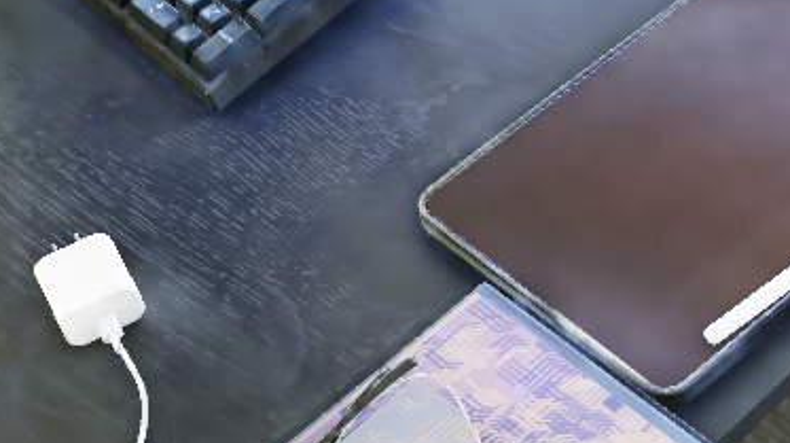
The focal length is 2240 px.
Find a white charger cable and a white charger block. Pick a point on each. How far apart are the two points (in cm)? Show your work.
White charger cable: at (111, 325), depth ≈ 111.9 cm
White charger block: at (100, 285), depth ≈ 112.0 cm
Gap across the image ≈ 2.1 cm
Depth gap = 112.0 - 111.9 = 0.1 cm
Distance = √(gap across the image² + depth gap²) = √(2.1² + 0.1²) = 2.1 cm
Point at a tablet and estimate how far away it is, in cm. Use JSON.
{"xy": [602, 234], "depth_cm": 111.8}
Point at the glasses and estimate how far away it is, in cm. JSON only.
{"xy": [420, 435], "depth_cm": 99.2}
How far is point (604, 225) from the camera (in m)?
1.12
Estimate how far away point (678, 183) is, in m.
1.13
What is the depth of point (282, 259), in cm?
115.1
